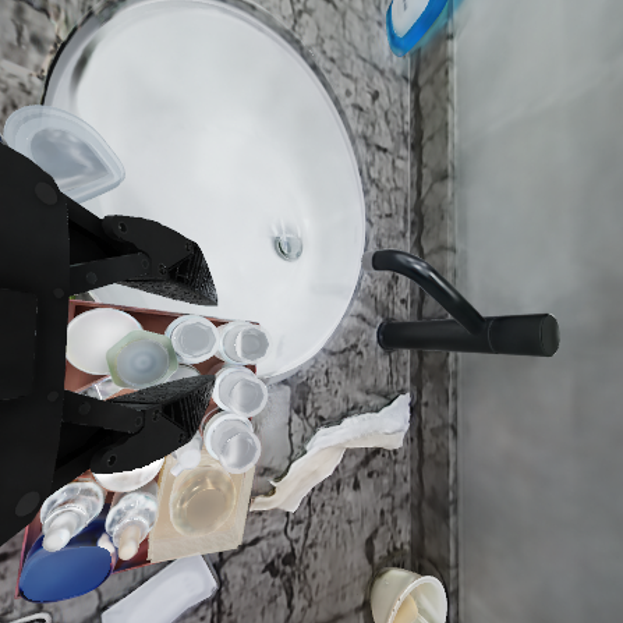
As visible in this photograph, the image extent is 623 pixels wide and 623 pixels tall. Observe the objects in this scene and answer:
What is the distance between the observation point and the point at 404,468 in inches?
16.47

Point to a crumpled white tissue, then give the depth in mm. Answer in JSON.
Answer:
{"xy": [319, 466], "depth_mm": 337}

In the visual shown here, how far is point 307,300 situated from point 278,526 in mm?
328

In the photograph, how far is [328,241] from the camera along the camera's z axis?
0.515 meters

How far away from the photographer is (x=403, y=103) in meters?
0.475

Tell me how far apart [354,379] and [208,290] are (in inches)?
10.71

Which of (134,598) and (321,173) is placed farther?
(321,173)

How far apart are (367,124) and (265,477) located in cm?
50.3

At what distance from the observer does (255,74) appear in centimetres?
44.2

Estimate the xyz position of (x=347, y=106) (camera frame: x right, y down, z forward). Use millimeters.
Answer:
(53, -291, 419)

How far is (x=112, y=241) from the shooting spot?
10.5 cm

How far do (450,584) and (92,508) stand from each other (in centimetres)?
43.4

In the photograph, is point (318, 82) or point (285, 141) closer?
point (318, 82)

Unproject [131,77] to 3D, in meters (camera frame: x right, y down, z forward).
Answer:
(-0.220, -0.286, 0.371)

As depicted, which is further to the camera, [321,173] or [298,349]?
[321,173]

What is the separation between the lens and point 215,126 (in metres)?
0.468

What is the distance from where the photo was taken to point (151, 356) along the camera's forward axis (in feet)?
0.666

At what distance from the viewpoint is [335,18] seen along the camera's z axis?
420 millimetres

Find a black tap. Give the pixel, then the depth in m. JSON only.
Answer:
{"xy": [526, 335], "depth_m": 0.242}
